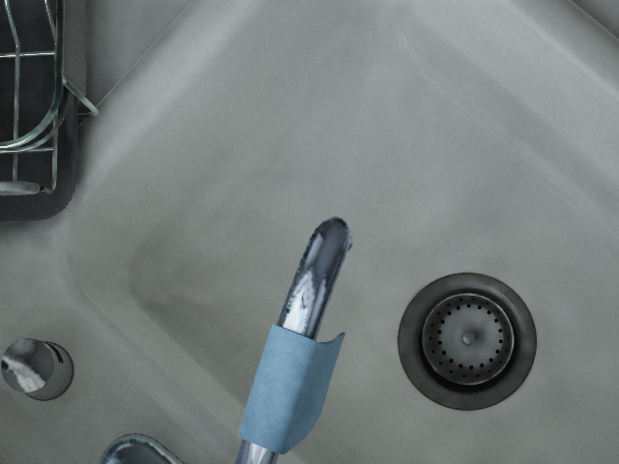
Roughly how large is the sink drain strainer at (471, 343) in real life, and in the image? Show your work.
Real span: about 7.9 cm
Edges: (435, 306), (500, 372)
Apparent span = sqrt((500 - 435)^2 + (372 - 306)^2) = 93 px
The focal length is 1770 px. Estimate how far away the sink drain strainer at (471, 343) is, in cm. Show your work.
Depth = focal length * real span / apparent span = 1770 * 7.9 / 93 = 150.4 cm
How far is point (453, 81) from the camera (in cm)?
152.7
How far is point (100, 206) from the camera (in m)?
1.387
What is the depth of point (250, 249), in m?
1.535
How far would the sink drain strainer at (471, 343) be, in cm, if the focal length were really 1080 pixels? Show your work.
Depth = focal length * real span / apparent span = 1080 * 7.9 / 93 = 91.7 cm
